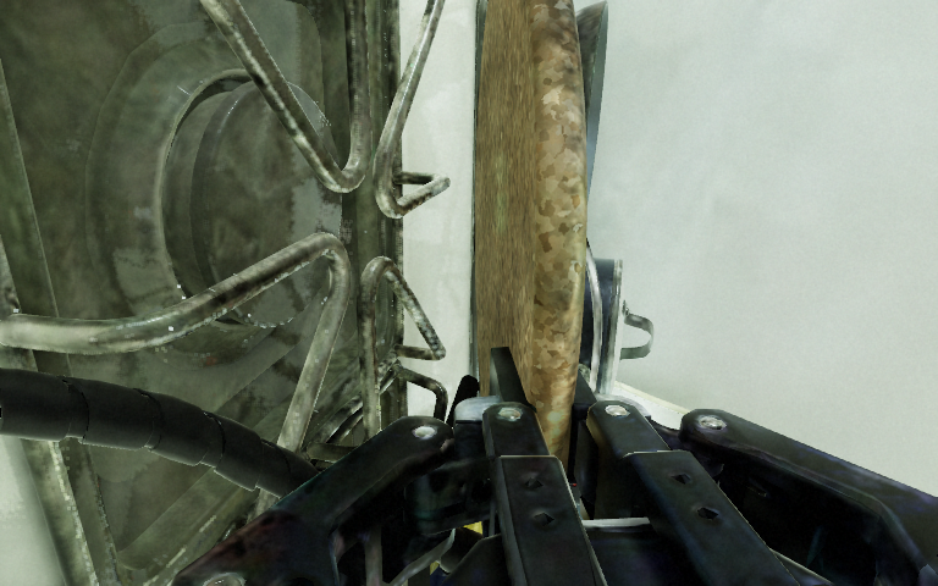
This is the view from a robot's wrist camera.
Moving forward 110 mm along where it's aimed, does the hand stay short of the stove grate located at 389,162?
no
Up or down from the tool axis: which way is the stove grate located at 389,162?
Move up.
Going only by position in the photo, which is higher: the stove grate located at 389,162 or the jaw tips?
The stove grate located at 389,162 is higher in the photo.
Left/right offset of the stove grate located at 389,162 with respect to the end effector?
Approximately 1.6 in to the left.
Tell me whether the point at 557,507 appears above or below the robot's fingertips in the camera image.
In the camera image, the point at 557,507 is below the robot's fingertips.
